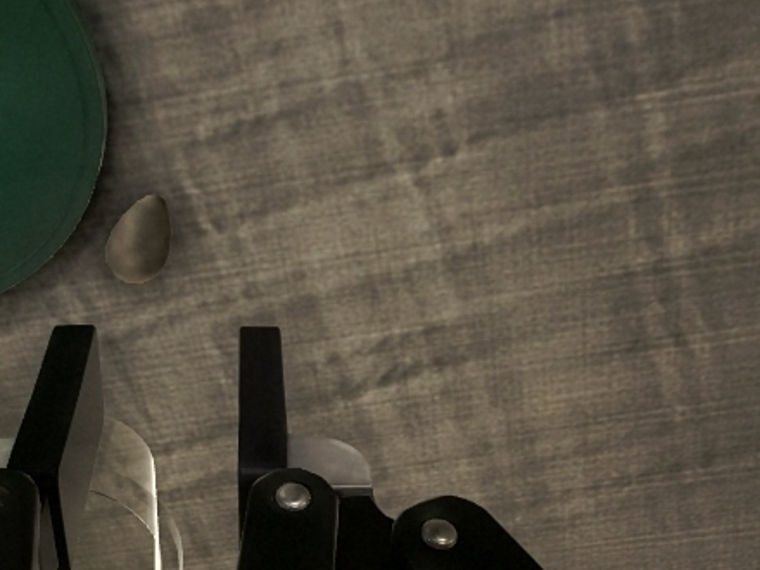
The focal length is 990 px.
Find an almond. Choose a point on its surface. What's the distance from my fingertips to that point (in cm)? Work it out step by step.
Where the fingertips would meet: at (169, 369), depth ≈ 17.6 cm
Almond: at (139, 227), depth ≈ 18.9 cm
Ahead = object depth − fingertip depth = 18.9 − 17.6 = 1.3 cm
Right of the fingertips ≈ -0.7 cm
Down from the fingertips ≈ -2.5 cm
Distance = √(ahead² + right² + down²) = √(1.3² + (-0.7)² + (-2.5)²) = 2.9 cm
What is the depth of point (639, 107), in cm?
18.6
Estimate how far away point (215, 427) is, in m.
0.22
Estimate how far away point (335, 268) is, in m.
0.20
